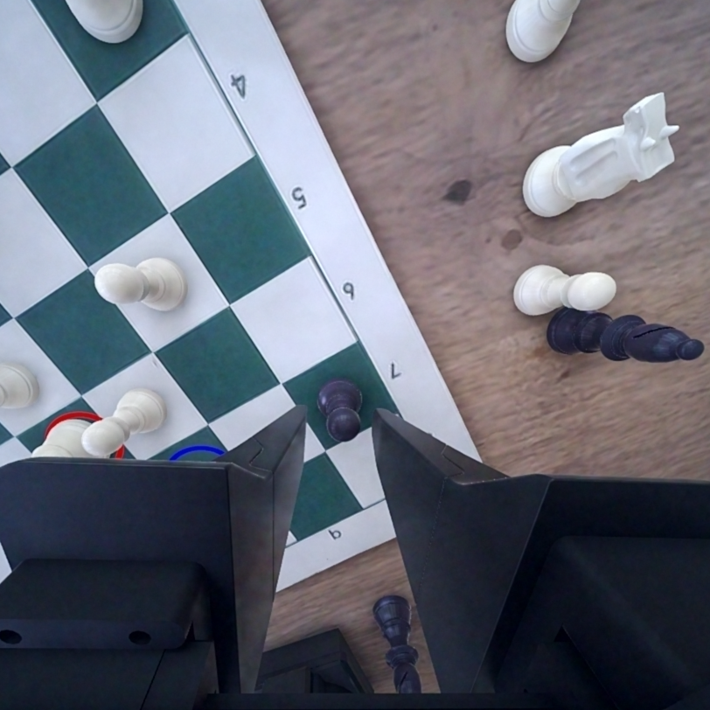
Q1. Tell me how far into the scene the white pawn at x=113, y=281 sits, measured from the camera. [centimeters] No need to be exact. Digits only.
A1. 8

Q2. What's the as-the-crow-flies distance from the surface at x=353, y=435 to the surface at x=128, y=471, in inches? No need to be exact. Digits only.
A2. 3

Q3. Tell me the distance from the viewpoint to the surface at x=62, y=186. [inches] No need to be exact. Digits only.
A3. 4

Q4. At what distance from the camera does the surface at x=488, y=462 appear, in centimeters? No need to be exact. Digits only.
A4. 15

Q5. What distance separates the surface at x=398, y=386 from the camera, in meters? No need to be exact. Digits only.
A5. 0.13

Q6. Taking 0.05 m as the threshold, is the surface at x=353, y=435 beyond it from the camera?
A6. Yes.

